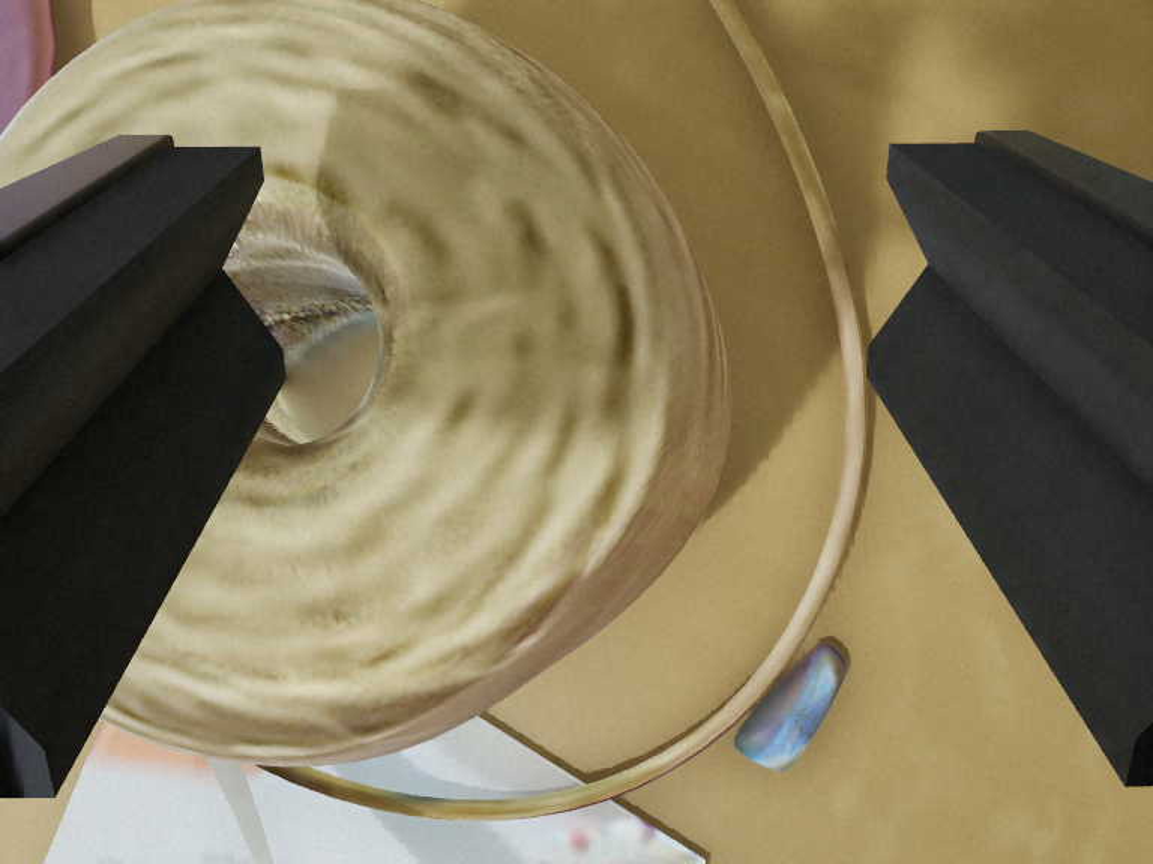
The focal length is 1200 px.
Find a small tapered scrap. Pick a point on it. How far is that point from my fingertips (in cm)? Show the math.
Where the fingertips would meet: pixel (575, 254), depth ≈ 10.9 cm
Small tapered scrap: pixel (781, 731), depth ≈ 19.4 cm
Forward = object depth - fingertip depth = 19.4 - 10.9 = 8.5 cm
Right of the fingertips ≈ 3.3 cm
Down from the fingertips ≈ 6.4 cm
Straight-line distance = sqrt(forward^2 + right^2 + down^2) = sqrt(8.5^2 + 3.3^2 + 6.4^2) = 11.1 cm
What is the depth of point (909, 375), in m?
0.099
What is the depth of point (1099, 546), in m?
0.068
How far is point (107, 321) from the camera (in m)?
0.066
